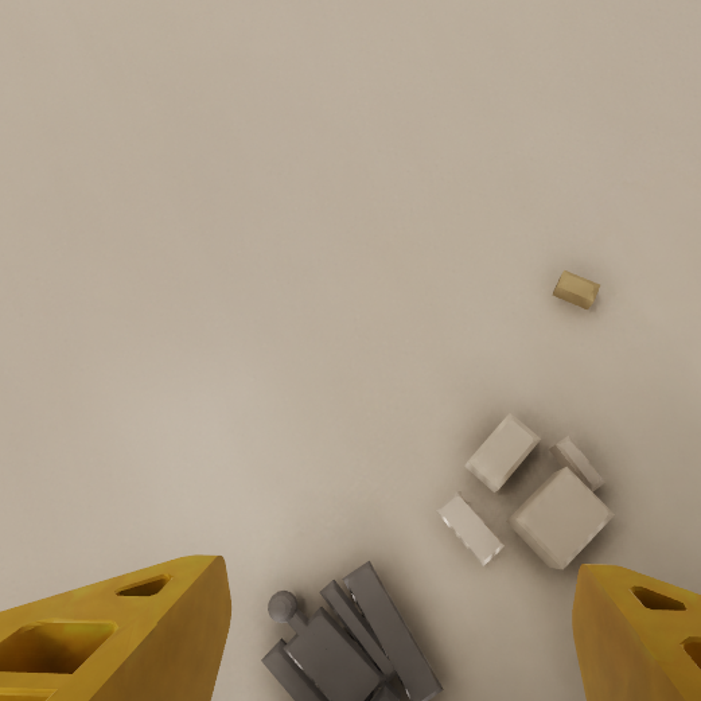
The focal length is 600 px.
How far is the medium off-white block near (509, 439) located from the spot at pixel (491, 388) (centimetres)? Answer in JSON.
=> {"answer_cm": 2.0}
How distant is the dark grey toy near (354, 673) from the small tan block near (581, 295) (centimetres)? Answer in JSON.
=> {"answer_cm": 11.4}
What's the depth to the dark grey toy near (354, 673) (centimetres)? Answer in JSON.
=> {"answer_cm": 14.5}
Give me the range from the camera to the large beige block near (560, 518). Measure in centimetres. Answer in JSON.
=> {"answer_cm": 13.9}
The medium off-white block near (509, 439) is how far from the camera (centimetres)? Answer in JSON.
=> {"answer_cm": 15.2}
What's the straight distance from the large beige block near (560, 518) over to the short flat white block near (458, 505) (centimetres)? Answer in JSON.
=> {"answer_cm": 2.7}
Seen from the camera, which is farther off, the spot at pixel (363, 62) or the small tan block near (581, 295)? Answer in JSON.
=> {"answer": "spot at pixel (363, 62)"}
